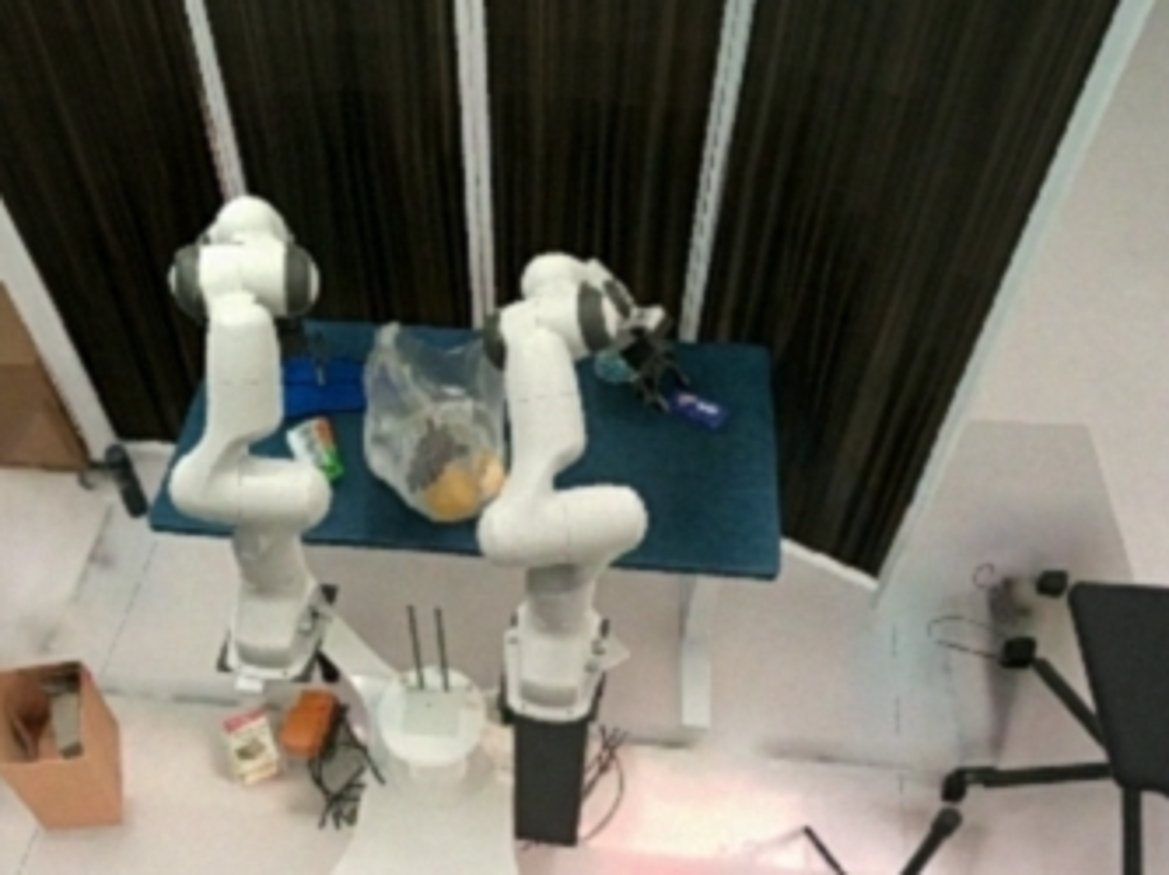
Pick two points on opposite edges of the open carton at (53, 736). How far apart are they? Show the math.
Actual span ≈ 38.0 cm
Endpoints: (47, 665), (63, 828)
Span in pixels = sqrt((63 - 47)^2 + (828 - 665)^2) = 164 px
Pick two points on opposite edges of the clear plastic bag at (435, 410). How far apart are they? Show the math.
Actual span ≈ 32.5 cm
Endpoints: (435, 347), (435, 521)
Span in pixels = 521 - 347 = 174 px
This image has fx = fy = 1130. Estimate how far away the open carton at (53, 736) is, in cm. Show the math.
Distance = focal length * actual span / span in pixels = 1130 * 38.0 / 164 = 261.8 cm
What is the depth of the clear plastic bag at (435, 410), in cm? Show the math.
Distance = focal length * actual span / span in pixels = 1130 * 32.5 / 174 = 211.1 cm
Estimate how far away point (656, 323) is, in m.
2.19
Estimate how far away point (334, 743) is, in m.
2.68
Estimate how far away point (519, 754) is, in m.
2.19
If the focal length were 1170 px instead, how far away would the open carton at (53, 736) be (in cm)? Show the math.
Distance = focal length * actual span / span in pixels = 1170 * 38.0 / 164 = 271.1 cm
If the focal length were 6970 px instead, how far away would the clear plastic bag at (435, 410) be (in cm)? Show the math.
Distance = focal length * actual span / span in pixels = 6970 * 32.5 / 174 = 1301.9 cm
